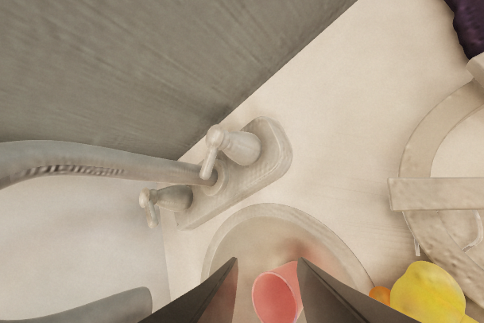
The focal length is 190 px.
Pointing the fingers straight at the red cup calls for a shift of 1.7 cm right and 10.9 cm down.
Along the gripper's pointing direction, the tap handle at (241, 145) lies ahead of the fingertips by 6.9 cm.
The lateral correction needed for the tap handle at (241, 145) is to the left.
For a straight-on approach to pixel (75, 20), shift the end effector 11.0 cm left and 11.6 cm up.
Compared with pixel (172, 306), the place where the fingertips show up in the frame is higher.
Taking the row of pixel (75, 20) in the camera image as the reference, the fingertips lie below it.
